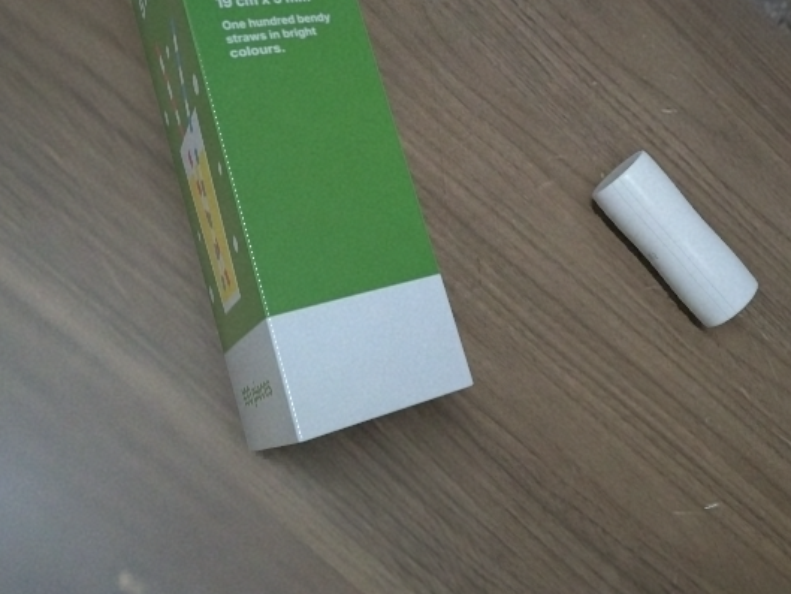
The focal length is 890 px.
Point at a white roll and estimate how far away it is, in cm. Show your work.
Pixel: (697, 282)
Edges: (614, 169), (738, 312)
Apparent span = sqrt((738 - 614)^2 + (312 - 169)^2) = 189 px
Physical span ≈ 8.2 cm
Depth = focal length * physical span / apparent span = 890 * 8.2 / 189 = 38.6 cm
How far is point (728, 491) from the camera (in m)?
0.39
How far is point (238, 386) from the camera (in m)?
0.31
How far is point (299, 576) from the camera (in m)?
0.31
